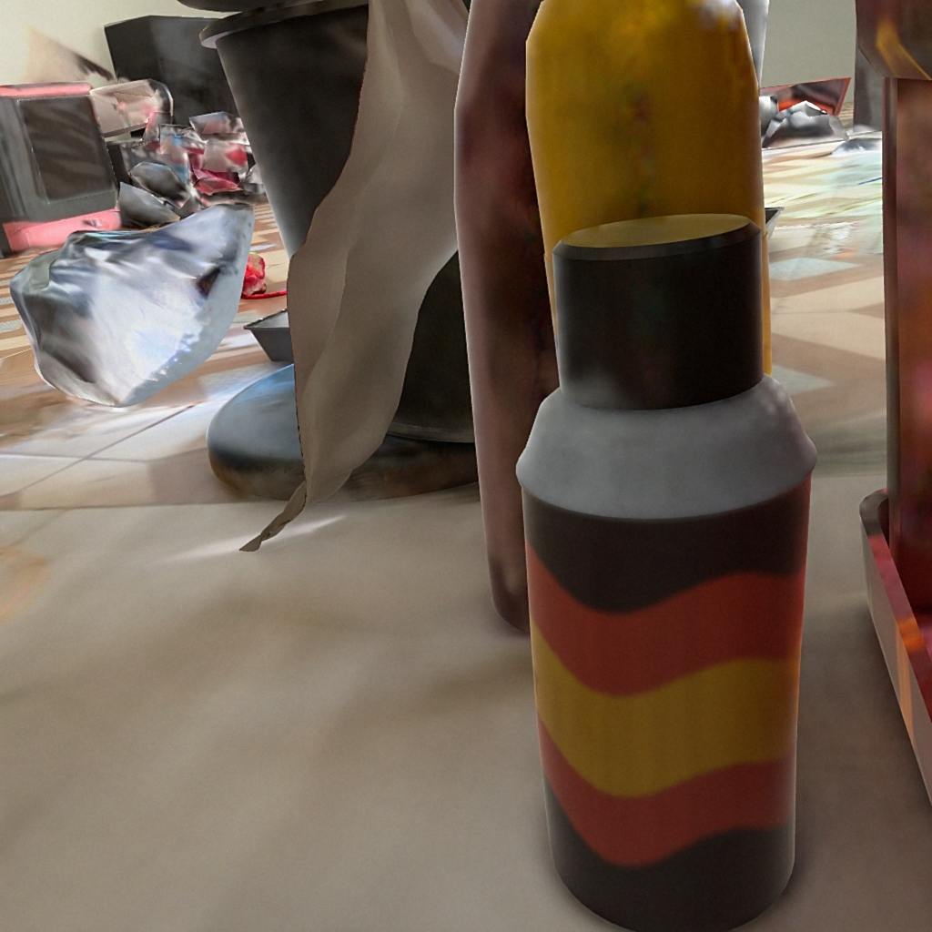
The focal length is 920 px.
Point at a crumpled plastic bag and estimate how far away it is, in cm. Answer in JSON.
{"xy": [138, 294], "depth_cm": 70.5}
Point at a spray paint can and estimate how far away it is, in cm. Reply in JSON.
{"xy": [698, 521], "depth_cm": 17.9}
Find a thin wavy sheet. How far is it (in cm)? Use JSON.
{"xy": [341, 281], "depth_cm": 37.1}
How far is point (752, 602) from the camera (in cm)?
18.9
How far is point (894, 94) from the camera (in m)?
0.273
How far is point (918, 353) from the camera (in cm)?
29.6
